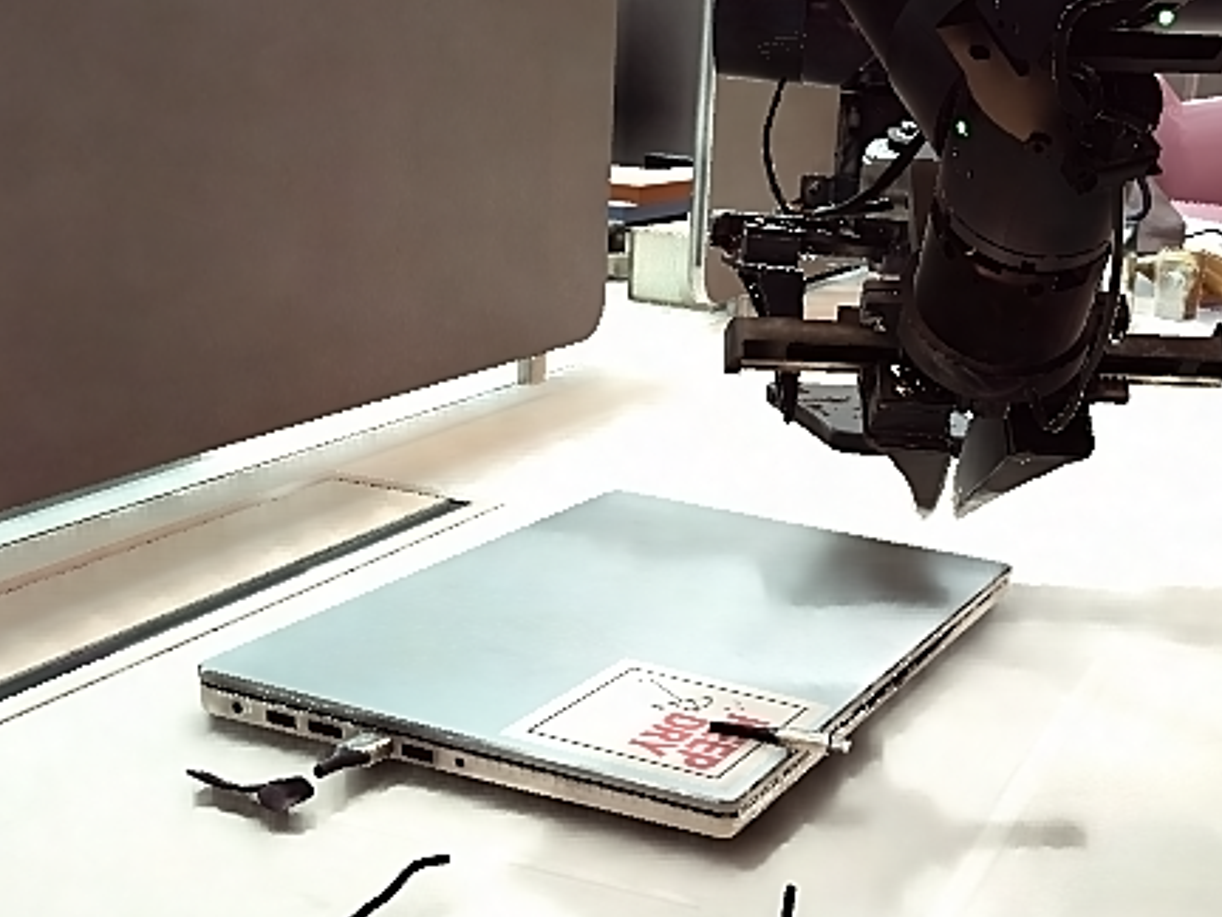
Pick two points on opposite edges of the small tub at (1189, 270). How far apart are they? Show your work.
Physical size ≈ 7.5 cm
Edge pixels: (1176, 322), (1182, 249)
Size in pixels = sqrt((1182 - 1176)^2 + (322 - 249)^2) = 73 px
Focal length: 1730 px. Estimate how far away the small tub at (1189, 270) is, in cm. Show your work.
Depth = focal length * physical size / size in pixels = 1730 * 7.5 / 73 = 177.7 cm
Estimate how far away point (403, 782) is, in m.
0.620
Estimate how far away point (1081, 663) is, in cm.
79.4
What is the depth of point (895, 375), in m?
0.563
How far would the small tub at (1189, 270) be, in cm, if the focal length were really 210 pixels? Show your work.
Depth = focal length * physical size / size in pixels = 210 * 7.5 / 73 = 21.6 cm
